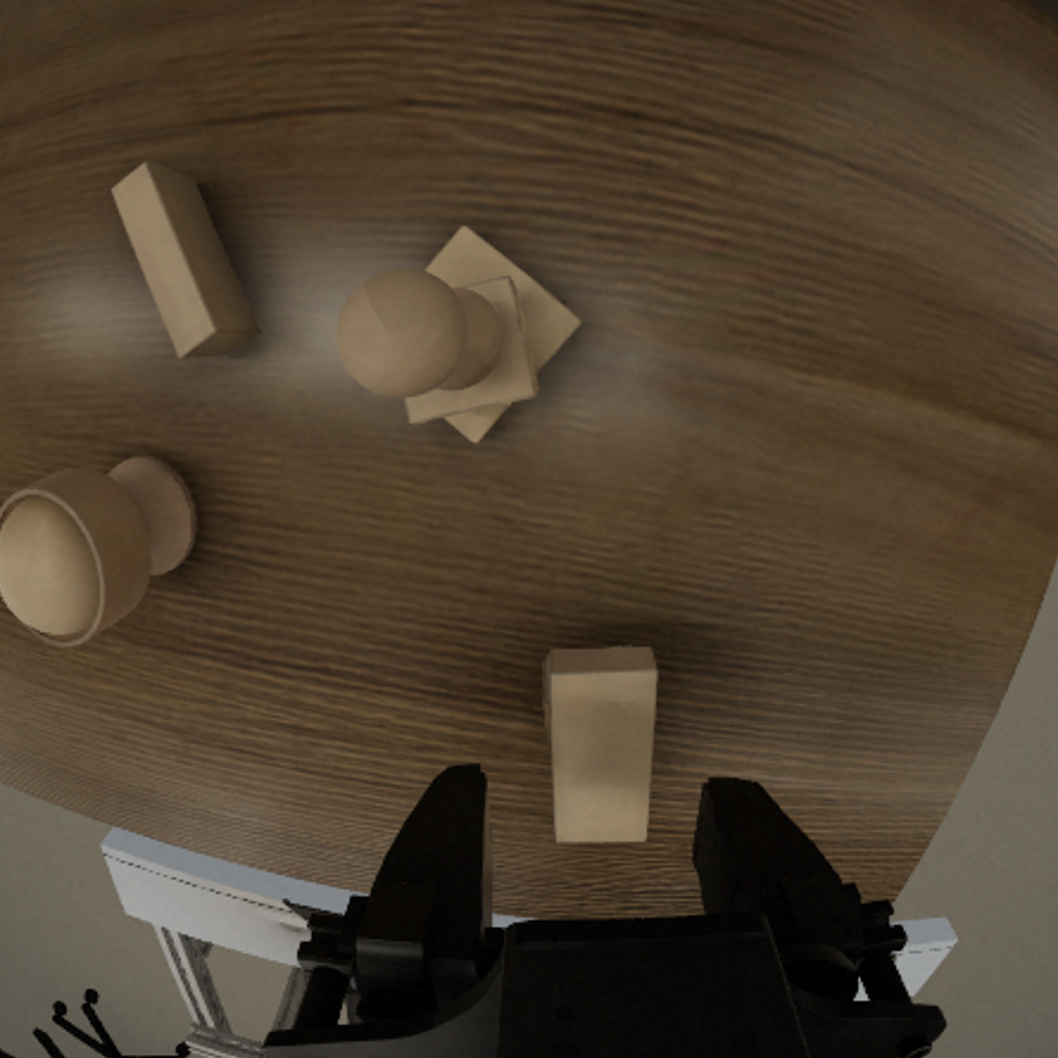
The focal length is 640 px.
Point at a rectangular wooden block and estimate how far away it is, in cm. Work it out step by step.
Pixel: (609, 738)
Endpoints: (552, 745), (653, 745)
Apparent size = 653 − 552 = 101 px
True size ≈ 2.8 cm
Depth = focal length × true size / apparent size = 640 × 2.8 / 101 = 17.7 cm
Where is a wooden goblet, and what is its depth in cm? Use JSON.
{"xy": [122, 507], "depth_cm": 15.0}
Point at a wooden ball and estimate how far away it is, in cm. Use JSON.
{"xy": [36, 586], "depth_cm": 12.8}
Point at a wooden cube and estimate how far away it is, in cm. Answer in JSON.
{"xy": [517, 374], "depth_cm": 14.2}
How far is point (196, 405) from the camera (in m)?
0.179
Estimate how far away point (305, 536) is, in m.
0.195
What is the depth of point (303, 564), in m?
0.199
